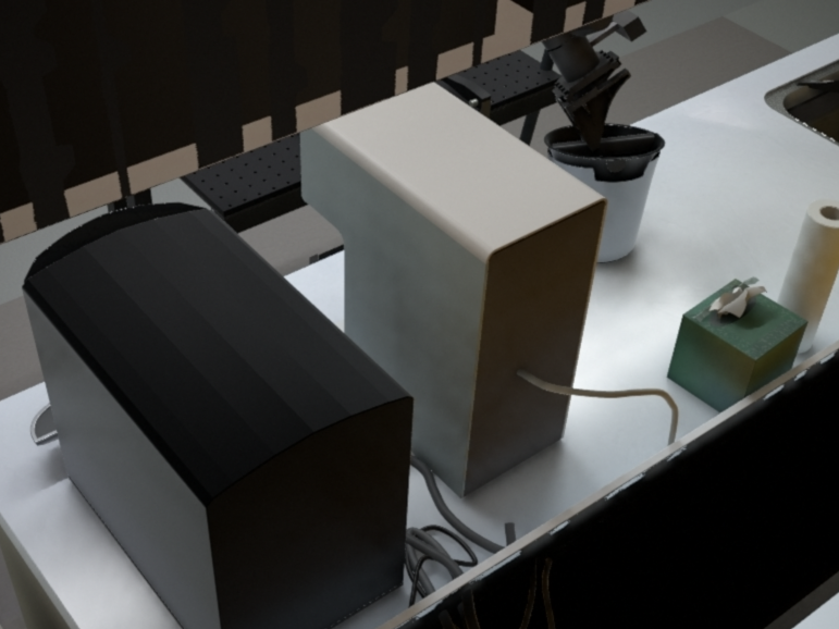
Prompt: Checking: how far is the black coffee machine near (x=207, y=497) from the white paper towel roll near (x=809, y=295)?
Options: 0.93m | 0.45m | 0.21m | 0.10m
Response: 0.93m

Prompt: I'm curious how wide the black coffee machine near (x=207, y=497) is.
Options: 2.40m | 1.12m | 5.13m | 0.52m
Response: 0.52m

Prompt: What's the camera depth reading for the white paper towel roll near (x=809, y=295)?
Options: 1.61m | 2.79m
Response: 1.61m

